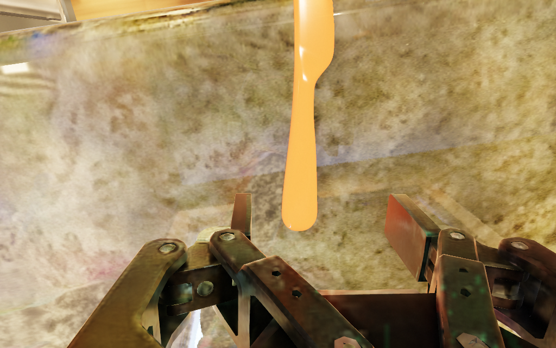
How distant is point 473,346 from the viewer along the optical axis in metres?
0.073

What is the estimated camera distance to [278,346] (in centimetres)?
8.1

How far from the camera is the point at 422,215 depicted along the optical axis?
0.146 metres

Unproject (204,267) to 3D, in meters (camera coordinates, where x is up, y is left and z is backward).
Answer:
(-0.028, 0.022, -0.113)

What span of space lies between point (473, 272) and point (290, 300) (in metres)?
0.050

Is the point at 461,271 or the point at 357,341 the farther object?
the point at 461,271

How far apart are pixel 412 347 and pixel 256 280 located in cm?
3.8

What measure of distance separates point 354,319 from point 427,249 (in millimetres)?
58

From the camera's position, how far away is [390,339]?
0.083 meters

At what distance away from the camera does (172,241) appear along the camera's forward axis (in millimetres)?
115

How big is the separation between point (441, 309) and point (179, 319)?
0.076 metres

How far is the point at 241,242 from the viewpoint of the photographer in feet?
0.378

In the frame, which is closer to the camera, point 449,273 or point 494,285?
point 449,273

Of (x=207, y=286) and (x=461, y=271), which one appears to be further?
(x=207, y=286)

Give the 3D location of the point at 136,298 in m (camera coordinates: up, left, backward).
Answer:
(-0.030, 0.034, -0.089)

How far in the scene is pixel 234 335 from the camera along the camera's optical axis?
0.110 metres

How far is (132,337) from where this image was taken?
0.078 m
